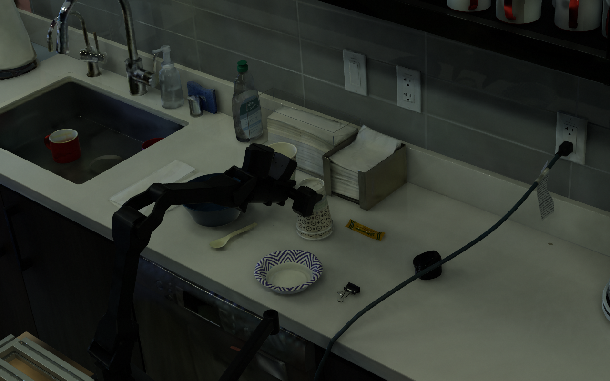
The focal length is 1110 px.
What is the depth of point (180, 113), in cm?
322.2
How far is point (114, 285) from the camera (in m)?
2.28
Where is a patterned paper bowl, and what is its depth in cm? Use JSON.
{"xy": [277, 265], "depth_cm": 252.4}
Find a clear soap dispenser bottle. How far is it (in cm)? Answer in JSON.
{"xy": [173, 83], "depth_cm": 321.0}
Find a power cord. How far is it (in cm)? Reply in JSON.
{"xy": [378, 301], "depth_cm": 230.0}
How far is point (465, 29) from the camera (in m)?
2.05
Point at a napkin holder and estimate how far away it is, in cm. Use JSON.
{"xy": [382, 186], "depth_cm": 272.9}
